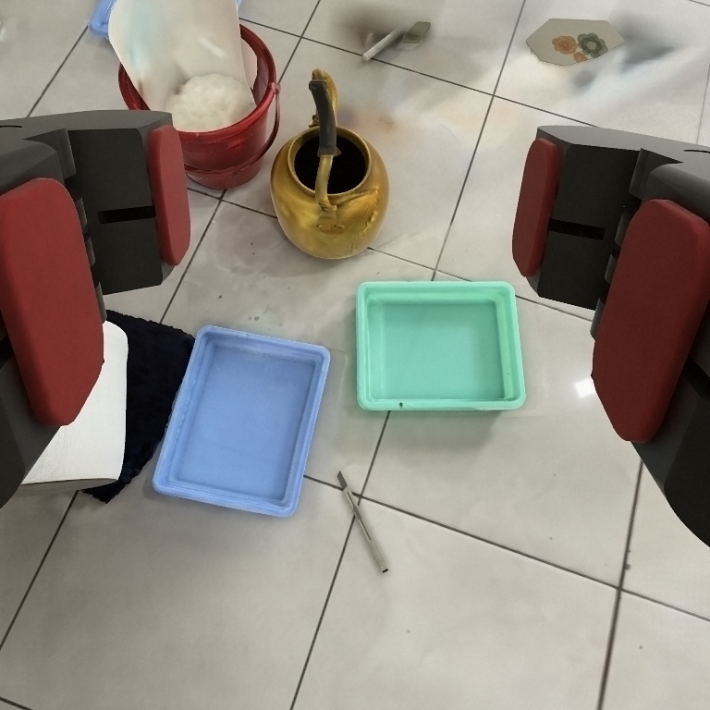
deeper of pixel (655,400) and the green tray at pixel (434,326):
the green tray at pixel (434,326)
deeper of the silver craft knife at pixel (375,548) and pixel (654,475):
the silver craft knife at pixel (375,548)
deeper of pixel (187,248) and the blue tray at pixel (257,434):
the blue tray at pixel (257,434)
